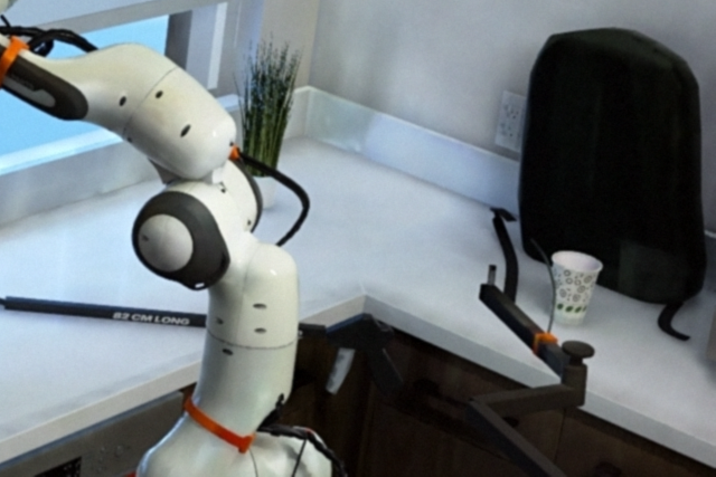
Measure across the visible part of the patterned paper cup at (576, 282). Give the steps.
True size ≈ 13.2 cm
Edge pixels: (576, 252), (576, 326)
Apparent size = 326 - 252 = 74 px
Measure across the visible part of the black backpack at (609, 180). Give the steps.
True size ≈ 48.8 cm
Edge pixels: (603, 28), (614, 291)
Apparent size = √((614 - 603)² + (291 - 28)²) = 263 px
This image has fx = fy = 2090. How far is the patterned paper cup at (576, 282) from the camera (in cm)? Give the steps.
Distance from the camera = focal length · true size / apparent size = 2090 · 13.2 / 74 = 372.8 cm
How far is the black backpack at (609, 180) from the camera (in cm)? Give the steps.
Distance from the camera = focal length · true size / apparent size = 2090 · 48.8 / 263 = 387.8 cm
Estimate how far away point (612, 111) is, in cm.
381.4
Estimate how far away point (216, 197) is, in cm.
244.5
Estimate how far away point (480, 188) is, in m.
4.248
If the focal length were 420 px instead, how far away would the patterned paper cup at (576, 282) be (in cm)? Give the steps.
Distance from the camera = focal length · true size / apparent size = 420 · 13.2 / 74 = 74.9 cm
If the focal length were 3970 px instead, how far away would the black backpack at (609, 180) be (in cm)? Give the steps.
Distance from the camera = focal length · true size / apparent size = 3970 · 48.8 / 263 = 736.6 cm
